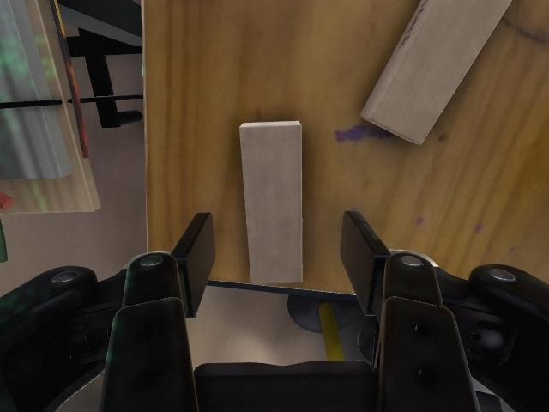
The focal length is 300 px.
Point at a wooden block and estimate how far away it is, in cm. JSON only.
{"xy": [268, 140], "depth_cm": 12.0}
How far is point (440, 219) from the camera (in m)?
0.149
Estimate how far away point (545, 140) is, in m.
0.135
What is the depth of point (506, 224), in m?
0.150
